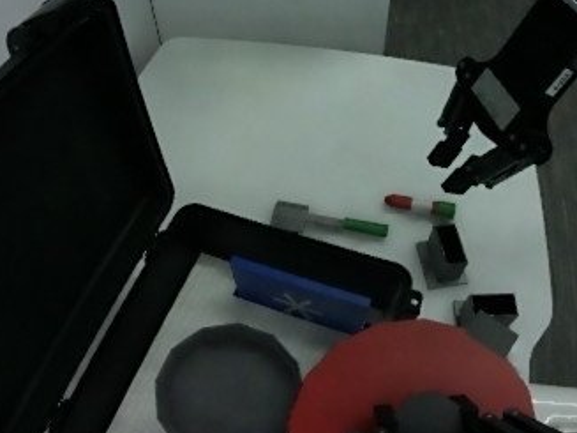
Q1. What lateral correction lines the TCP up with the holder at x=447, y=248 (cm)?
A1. right: 10.7 centimeters

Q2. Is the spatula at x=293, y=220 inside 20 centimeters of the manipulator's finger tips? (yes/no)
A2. no

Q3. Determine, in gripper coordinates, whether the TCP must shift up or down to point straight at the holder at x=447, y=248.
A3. up

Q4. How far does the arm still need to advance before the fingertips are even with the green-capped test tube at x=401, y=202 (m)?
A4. about 0.339 meters

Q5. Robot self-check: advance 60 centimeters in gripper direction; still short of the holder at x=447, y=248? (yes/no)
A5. no

